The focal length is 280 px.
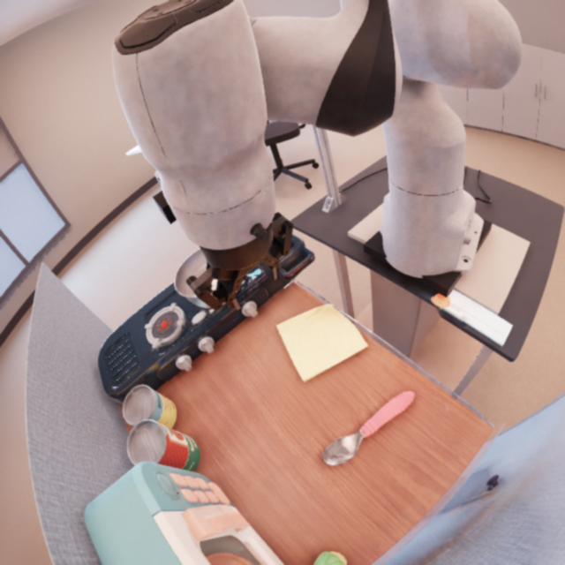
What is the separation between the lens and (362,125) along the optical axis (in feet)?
0.58

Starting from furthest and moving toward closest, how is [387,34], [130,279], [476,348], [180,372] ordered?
1. [130,279]
2. [476,348]
3. [180,372]
4. [387,34]

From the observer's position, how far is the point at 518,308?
0.33m

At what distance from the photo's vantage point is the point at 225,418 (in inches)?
14.16

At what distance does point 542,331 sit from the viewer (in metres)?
0.86

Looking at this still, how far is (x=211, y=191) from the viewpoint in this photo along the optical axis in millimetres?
169

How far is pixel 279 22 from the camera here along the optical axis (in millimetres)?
140

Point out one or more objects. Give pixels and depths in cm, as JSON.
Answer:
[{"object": "yellow folded cloth", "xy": [309, 340], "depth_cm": 40.2}, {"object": "spoon", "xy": [333, 455], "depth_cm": 28.7}]

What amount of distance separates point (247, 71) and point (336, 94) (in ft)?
0.23

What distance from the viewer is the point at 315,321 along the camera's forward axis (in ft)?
1.38

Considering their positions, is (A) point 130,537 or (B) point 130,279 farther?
(B) point 130,279

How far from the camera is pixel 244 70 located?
113 millimetres

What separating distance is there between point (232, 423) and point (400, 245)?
35.5cm

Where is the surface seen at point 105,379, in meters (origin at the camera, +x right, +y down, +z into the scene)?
(-0.310, 0.169, 0.404)

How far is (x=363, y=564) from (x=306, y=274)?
136.9 cm

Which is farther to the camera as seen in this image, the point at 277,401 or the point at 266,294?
the point at 266,294

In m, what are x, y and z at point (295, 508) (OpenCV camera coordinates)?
(0.015, 0.265, 0.255)

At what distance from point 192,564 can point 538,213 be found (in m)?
0.80
